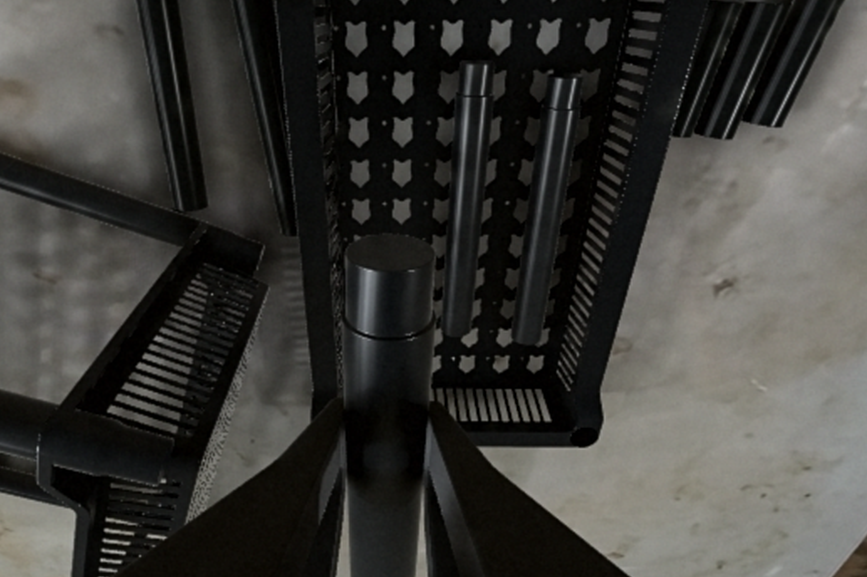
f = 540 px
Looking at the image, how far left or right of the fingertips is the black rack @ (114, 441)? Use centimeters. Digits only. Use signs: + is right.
-8.0
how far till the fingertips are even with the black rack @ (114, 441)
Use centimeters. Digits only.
2.4
